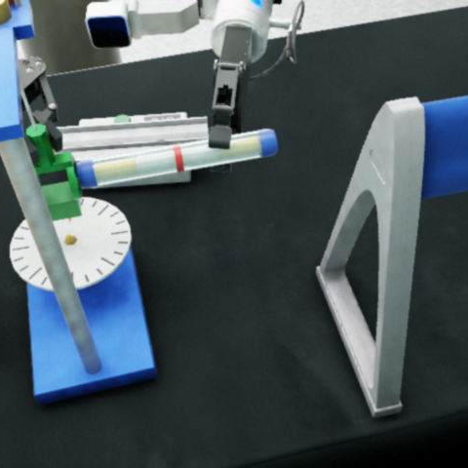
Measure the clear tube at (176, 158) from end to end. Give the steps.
True size ≈ 17.1 cm
Edges: (78, 175), (276, 141)
Size in pixels = sqrt((276 - 78)^2 + (175 - 141)^2) = 201 px
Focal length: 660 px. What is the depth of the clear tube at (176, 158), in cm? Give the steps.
Depth = focal length * true size / size in pixels = 660 * 17.1 / 201 = 56.1 cm
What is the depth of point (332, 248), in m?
0.609
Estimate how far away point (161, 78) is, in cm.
90.5
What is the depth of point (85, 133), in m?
0.776
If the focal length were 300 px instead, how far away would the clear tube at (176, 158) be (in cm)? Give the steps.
Depth = focal length * true size / size in pixels = 300 * 17.1 / 201 = 25.5 cm
